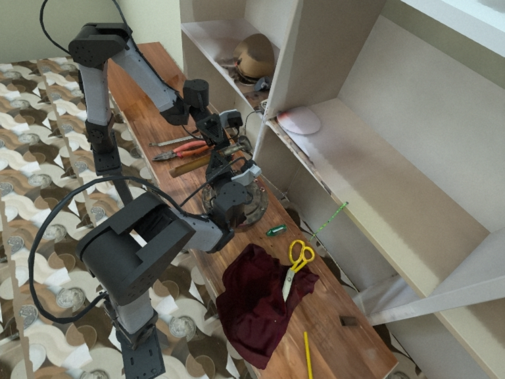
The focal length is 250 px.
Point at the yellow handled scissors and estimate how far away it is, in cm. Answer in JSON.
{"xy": [286, 289], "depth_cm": 70.6}
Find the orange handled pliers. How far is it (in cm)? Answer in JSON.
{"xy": [171, 154], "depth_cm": 90.7}
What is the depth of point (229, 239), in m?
0.563
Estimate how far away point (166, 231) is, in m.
0.325
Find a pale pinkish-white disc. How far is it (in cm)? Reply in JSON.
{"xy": [300, 114], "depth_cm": 80.8}
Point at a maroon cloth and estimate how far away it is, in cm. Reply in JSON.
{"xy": [236, 311], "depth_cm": 64.9}
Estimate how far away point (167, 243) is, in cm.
31.7
